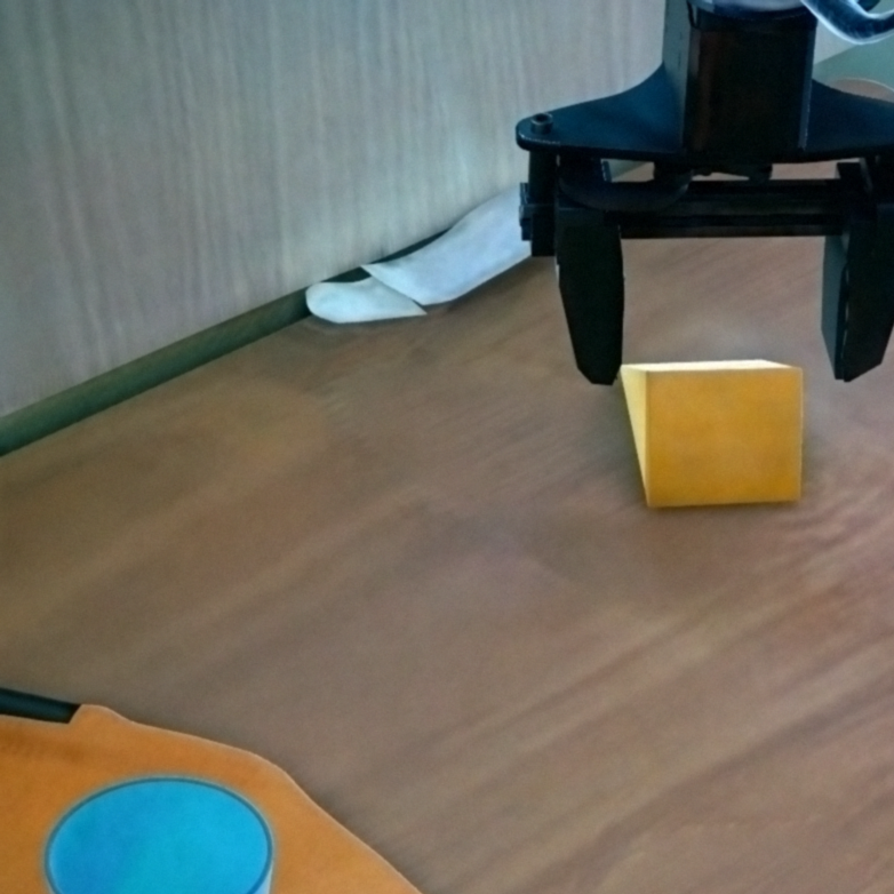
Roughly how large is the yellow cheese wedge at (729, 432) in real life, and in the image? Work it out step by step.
Physical size ~ 4.2 cm
Opposite edges: (634, 436), (801, 430)
Apparent size = sqrt((801 - 634)**2 + (436 - 430)**2) = 167 px
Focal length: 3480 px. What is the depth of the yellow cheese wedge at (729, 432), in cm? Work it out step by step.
Distance from the camera = focal length * physical size / apparent size = 3480 * 4.2 / 167 = 87.5 cm
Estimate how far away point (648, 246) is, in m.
0.923
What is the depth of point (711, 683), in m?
0.782
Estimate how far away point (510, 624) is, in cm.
79.4
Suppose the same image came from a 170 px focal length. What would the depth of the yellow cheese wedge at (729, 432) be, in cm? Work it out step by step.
Distance from the camera = focal length * physical size / apparent size = 170 * 4.2 / 167 = 4.3 cm
